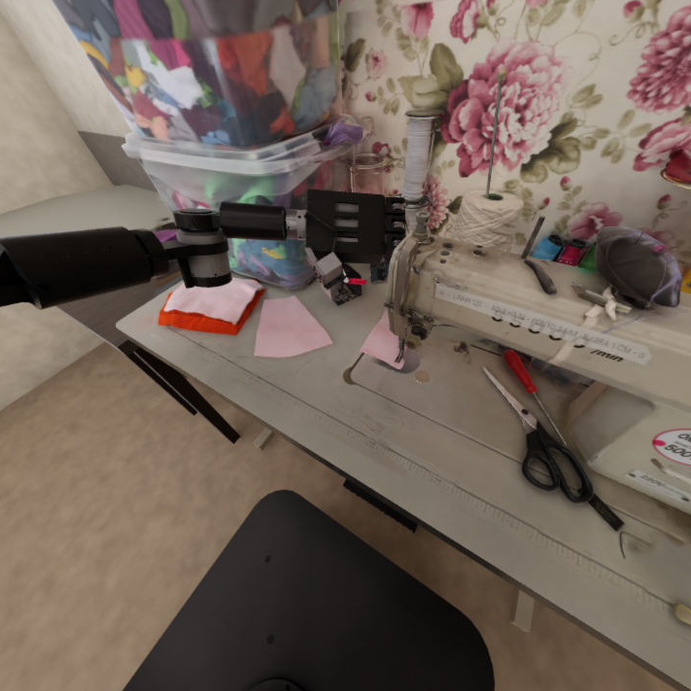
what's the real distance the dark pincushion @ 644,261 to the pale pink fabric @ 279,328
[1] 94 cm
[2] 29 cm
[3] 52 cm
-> [3] 52 cm
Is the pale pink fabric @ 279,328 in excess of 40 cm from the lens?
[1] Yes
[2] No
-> [1] Yes
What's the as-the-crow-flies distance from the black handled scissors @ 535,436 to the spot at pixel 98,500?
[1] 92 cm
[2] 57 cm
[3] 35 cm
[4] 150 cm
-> [4] 150 cm
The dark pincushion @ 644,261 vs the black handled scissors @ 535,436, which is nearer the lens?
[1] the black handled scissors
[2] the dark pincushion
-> [2] the dark pincushion
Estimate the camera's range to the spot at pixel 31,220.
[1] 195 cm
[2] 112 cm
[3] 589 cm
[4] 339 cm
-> [2] 112 cm
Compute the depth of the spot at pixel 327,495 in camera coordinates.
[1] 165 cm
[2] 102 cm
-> [2] 102 cm
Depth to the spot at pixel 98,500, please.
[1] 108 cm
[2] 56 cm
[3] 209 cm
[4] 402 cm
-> [1] 108 cm
